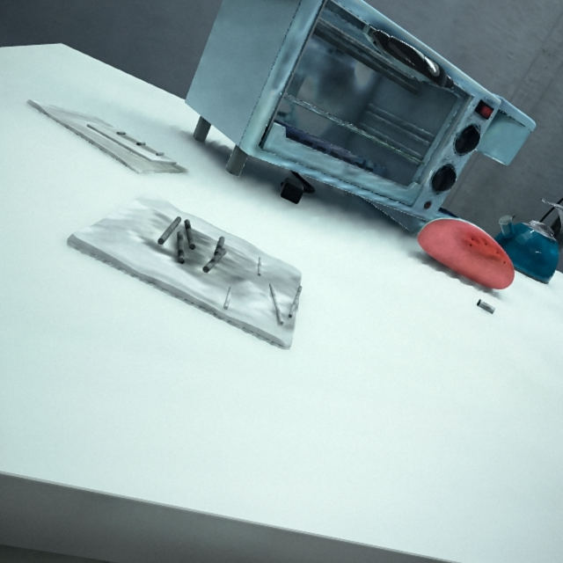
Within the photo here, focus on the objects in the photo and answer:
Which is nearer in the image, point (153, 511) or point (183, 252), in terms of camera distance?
point (153, 511)

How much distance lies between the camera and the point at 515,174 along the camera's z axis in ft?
5.42

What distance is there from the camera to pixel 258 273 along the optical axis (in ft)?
1.01

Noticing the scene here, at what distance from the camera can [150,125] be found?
1.933ft

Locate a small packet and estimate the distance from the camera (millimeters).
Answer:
(134, 156), 424 millimeters

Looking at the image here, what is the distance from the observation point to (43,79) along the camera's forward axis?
1.800 ft

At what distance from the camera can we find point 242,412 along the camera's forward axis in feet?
0.62

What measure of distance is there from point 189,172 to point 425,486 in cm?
35.7

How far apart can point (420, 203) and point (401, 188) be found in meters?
0.05

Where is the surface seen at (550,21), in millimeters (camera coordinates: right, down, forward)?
(762, -738, 1447)

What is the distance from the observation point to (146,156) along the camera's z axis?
16.89 inches

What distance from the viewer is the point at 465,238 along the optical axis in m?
0.59

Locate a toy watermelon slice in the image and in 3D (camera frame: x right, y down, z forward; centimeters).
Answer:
(487, 260), at (23.9, -2.4, 59.2)

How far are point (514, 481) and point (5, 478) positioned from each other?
0.21 metres

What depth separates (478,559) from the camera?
0.571 feet

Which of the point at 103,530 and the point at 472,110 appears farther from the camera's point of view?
the point at 472,110

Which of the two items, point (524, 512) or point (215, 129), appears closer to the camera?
point (524, 512)

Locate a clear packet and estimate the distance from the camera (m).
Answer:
[213,282], 0.270 m

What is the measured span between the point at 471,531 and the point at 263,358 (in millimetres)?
105

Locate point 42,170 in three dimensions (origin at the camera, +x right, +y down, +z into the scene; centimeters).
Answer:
(-14.7, -6.8, 31.3)
